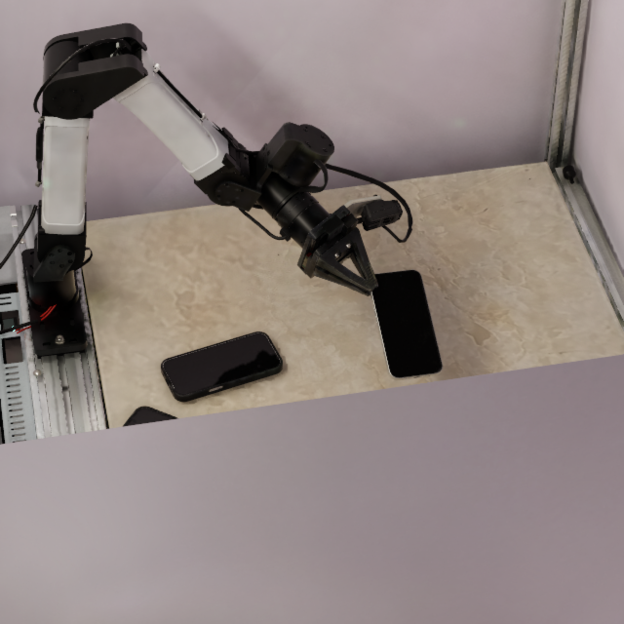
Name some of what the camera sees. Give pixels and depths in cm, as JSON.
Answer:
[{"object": "black phone", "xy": [409, 319], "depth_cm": 245.2}]

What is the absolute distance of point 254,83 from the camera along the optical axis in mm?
2695

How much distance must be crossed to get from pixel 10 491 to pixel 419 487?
0.302m

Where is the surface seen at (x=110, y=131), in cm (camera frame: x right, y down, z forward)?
(-28.3, -25.5, 270.1)

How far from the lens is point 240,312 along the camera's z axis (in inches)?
102.61

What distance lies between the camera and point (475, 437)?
4.571 ft

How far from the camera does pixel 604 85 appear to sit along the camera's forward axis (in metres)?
2.669

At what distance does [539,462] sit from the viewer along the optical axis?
1.428m

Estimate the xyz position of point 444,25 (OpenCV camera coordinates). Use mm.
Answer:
(185, -402, 2693)

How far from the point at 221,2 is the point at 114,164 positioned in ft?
0.998

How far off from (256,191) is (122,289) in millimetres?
297

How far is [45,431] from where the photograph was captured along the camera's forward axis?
2.461 m

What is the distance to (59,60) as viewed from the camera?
2.317m

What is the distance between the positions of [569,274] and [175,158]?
58.7 centimetres

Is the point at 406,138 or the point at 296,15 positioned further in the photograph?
the point at 406,138

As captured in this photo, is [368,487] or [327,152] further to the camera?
[327,152]

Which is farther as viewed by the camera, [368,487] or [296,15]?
[296,15]

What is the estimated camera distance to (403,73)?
2737 millimetres
